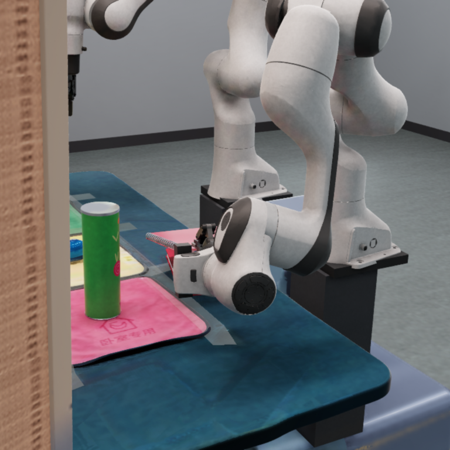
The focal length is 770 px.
Question: How much is the width of the green chips can at <101, 229> in meters?
Answer: approximately 0.07 meters

